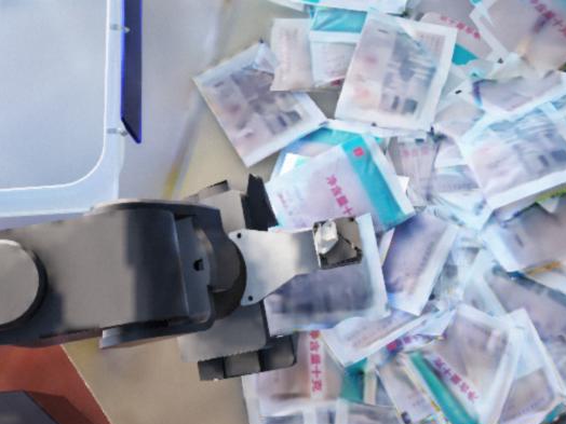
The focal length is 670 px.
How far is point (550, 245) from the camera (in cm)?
49.5
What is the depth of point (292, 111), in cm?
59.4
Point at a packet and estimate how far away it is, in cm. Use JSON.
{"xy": [416, 71], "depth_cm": 57.7}
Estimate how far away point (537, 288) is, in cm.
49.8
